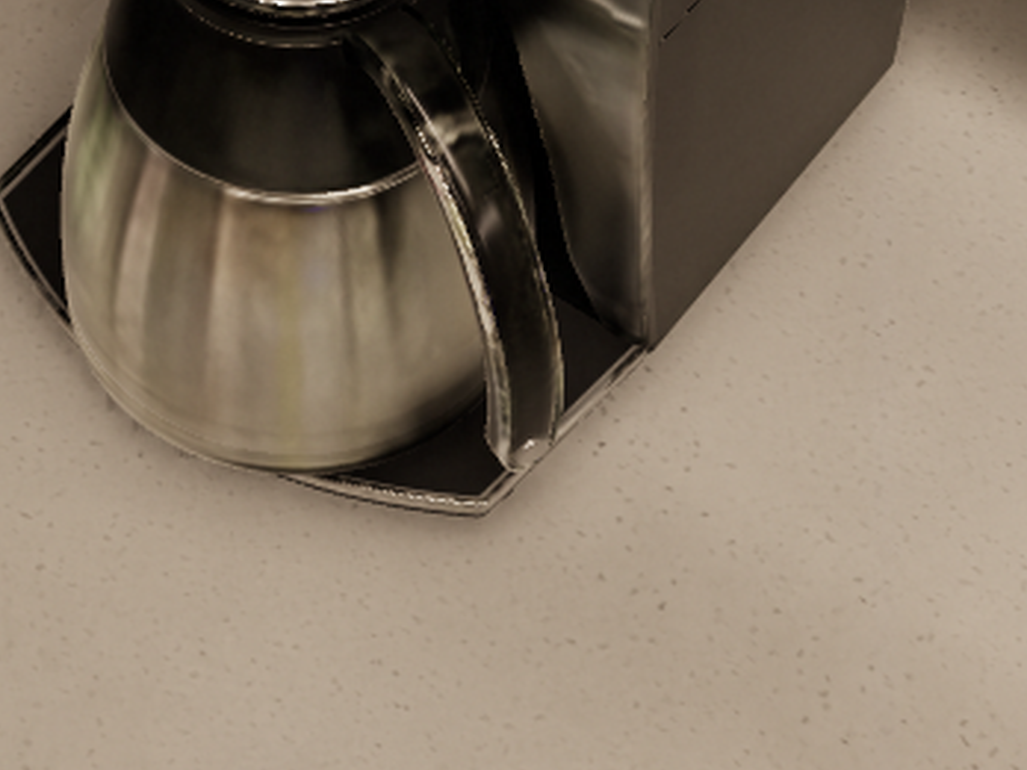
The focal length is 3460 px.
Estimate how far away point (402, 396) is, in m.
1.078
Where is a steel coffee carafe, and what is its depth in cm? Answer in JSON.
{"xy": [302, 261], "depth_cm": 102.1}
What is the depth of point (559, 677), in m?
1.083
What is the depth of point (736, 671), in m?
1.089
